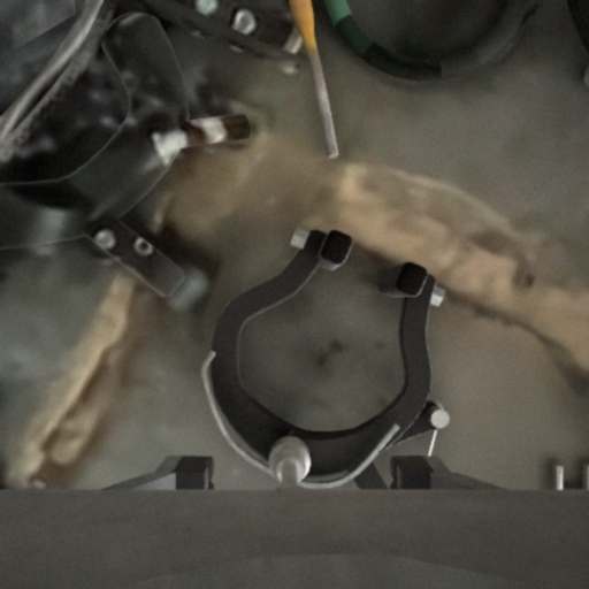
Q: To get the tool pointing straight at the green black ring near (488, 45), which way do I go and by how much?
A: 8.9 cm to the right and 17.6 cm up.
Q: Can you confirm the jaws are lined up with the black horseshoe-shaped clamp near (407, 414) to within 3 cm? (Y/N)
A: N.
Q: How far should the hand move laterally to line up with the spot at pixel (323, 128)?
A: 1.1 cm to the right.
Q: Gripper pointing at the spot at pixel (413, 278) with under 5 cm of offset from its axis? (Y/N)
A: N.
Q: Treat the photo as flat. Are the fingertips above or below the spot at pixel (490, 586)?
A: Above.
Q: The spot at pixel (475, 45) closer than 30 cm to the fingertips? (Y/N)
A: Y.
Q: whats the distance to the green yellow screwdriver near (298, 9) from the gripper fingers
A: Approximately 19.3 cm.
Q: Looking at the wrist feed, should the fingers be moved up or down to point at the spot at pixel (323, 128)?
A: Up.
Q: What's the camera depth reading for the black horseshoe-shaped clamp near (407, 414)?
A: Approximately 20.3 cm.
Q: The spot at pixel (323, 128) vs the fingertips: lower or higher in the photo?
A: Higher.
